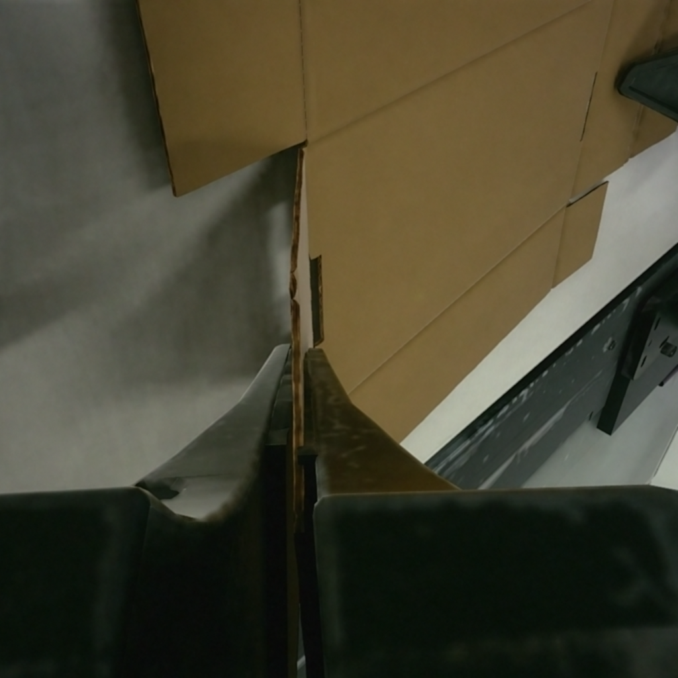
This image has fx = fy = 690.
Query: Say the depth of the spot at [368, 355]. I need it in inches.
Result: 9in
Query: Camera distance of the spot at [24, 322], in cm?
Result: 15cm
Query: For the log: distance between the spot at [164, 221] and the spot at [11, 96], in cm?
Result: 4cm
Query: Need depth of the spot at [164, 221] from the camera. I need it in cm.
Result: 16cm
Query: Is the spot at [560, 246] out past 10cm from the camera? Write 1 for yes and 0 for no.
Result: 1
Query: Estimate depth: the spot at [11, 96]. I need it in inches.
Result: 5in
